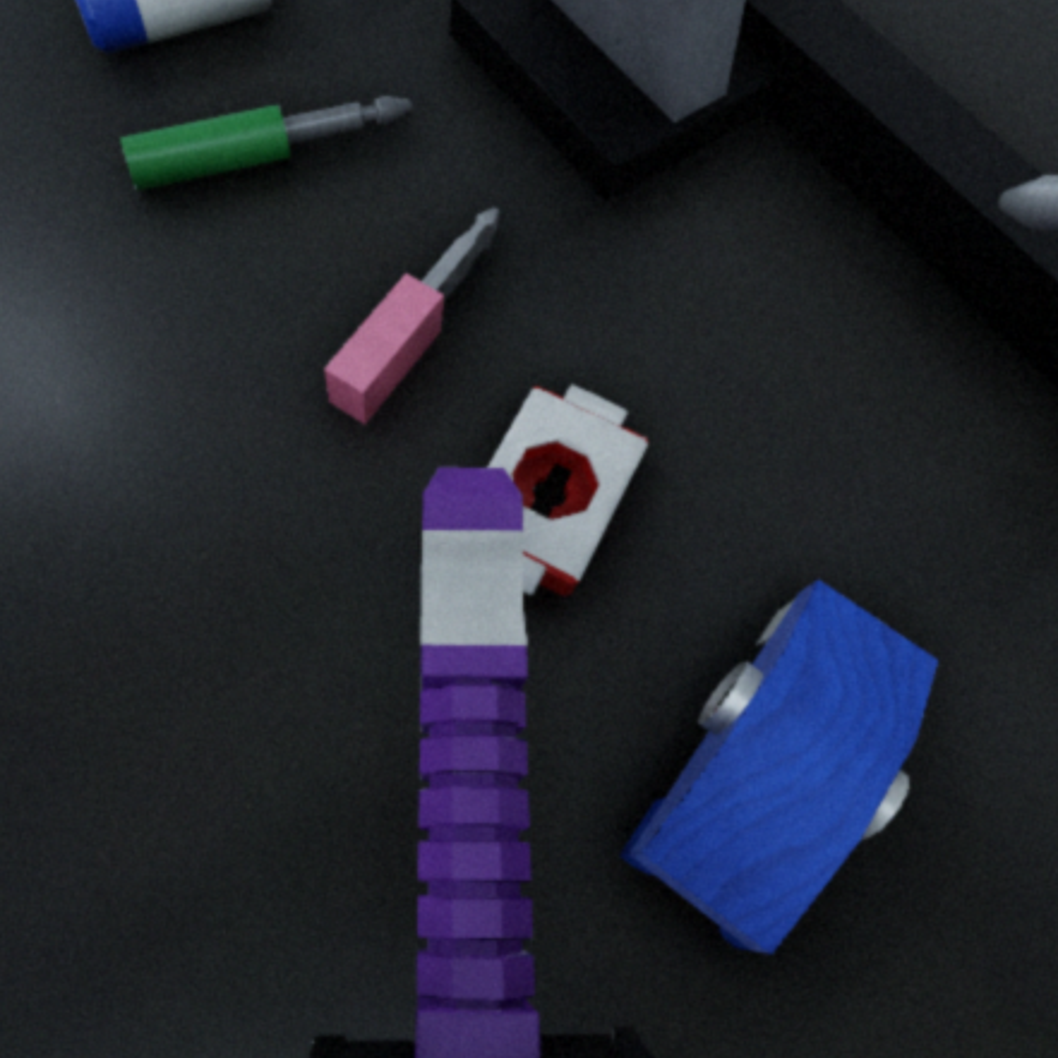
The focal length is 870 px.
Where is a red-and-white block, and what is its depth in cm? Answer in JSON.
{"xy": [586, 445], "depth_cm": 21.3}
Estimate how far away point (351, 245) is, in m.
0.25
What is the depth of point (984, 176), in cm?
23.1
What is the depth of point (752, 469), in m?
0.23
